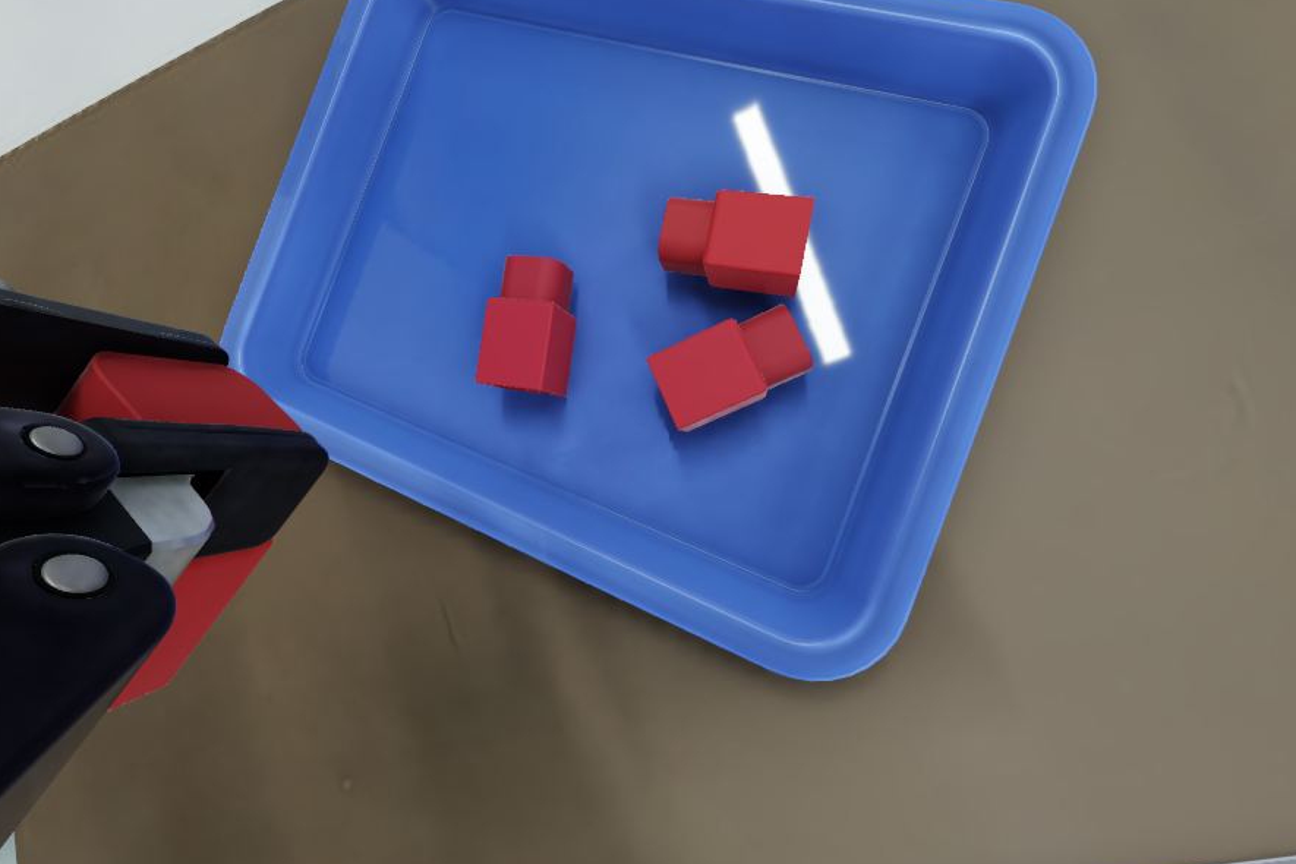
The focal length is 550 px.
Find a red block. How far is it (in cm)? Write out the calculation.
Location: (749, 356)
Edge pixels: (663, 395), (801, 334)
Span in pixels = √((801 − 663)² + (395 − 334)²) = 151 px
True span ≈ 5.7 cm
Distance from the camera = focal length × true span ÷ span in pixels = 550 × 5.7 ÷ 151 = 20.8 cm
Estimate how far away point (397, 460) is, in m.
0.25
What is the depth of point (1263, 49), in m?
0.21
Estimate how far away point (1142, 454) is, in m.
0.21
